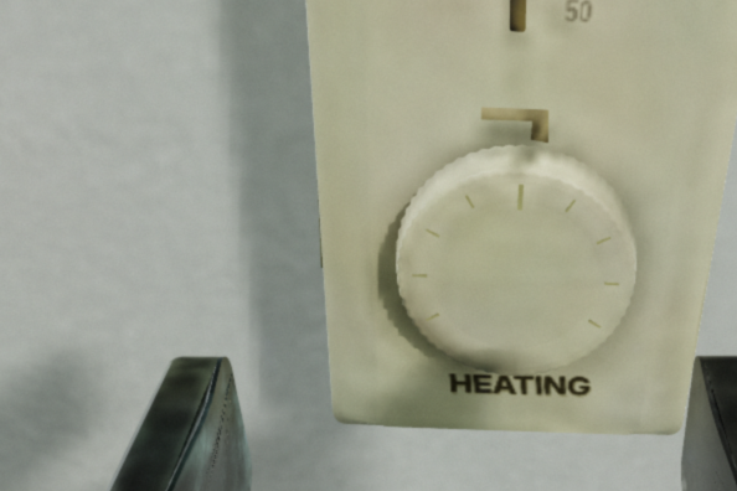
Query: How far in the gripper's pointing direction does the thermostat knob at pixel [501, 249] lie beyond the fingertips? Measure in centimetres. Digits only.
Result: 3.9
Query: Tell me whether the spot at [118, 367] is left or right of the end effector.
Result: left
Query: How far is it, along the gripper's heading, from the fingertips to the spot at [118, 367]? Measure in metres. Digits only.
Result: 0.088
